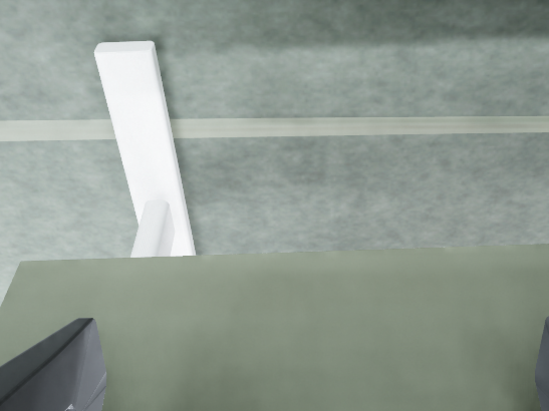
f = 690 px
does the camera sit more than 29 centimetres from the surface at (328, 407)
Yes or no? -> No
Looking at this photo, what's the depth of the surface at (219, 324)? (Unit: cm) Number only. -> 16.0
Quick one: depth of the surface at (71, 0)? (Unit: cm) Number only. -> 71.6
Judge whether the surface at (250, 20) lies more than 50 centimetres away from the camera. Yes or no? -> Yes
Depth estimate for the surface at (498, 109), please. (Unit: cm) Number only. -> 78.0
